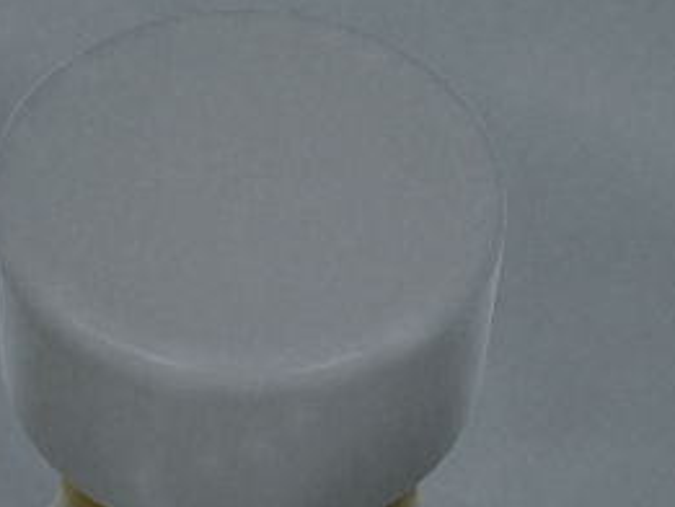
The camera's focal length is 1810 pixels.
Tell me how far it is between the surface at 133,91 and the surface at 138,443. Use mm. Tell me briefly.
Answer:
Estimated: 24 mm.
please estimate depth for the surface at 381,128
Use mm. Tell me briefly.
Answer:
Around 116 mm.
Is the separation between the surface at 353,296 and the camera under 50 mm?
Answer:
no
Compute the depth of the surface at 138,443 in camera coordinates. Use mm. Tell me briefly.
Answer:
The depth is 108 mm.
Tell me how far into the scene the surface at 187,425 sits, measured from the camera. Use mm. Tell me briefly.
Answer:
Around 106 mm.
